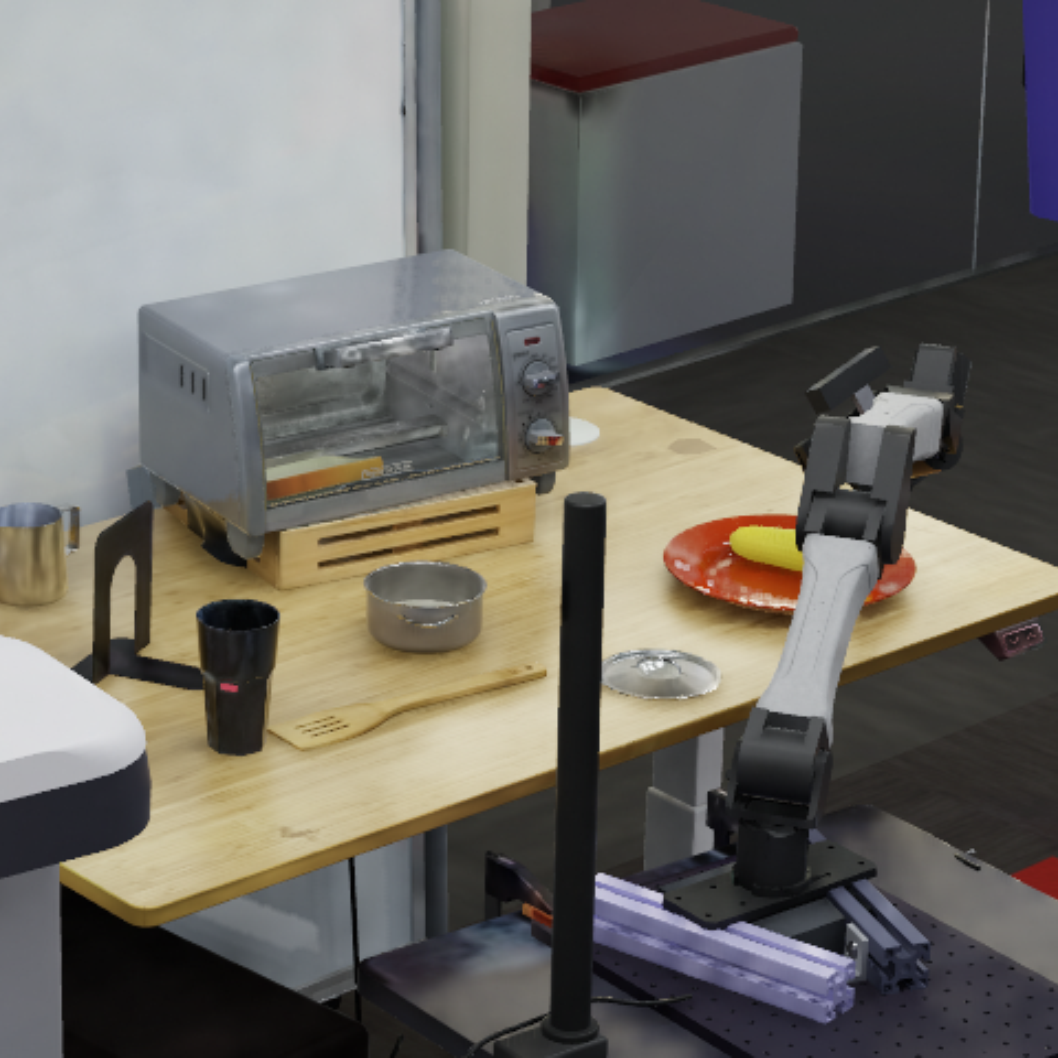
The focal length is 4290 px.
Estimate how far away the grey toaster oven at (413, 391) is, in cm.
438.9
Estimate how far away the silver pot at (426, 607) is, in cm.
418.0
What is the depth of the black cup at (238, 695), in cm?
393.5
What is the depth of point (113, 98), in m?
4.40
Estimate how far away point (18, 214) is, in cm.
435.4
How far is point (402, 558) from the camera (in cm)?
436.4
